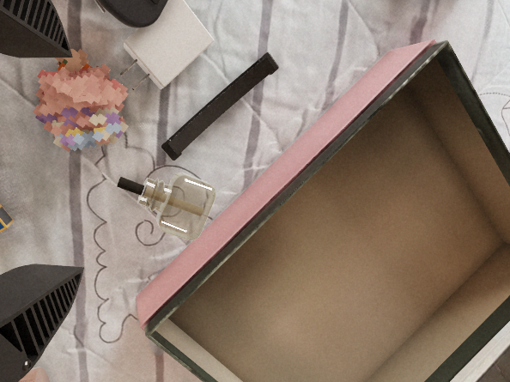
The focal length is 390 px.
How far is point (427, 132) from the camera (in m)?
0.340
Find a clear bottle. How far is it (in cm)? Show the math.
Position in the image: (194, 209)
Endpoints: (118, 181), (208, 216)
Size in the image = sqrt((208 - 118)^2 + (216 - 181)^2) = 97 px
Real size: about 6.7 cm
Depth = focal length * real size / size in the image = 390 * 6.7 / 97 = 26.9 cm
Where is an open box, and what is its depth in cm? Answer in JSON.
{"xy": [403, 272], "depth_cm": 36.9}
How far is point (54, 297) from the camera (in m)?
0.144
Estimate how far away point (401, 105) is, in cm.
32.7
